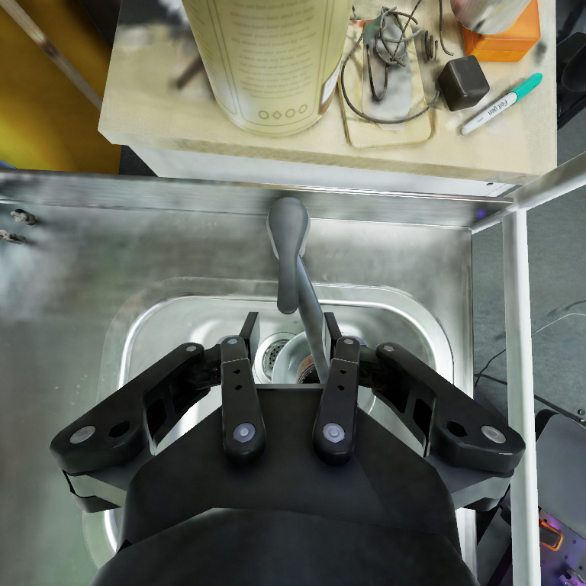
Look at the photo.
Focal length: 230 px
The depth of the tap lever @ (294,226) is 20.8 cm.
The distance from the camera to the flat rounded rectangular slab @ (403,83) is 31.8 cm.
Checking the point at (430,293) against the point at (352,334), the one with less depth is the point at (430,293).
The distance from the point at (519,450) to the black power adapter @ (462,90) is 42.6 cm.
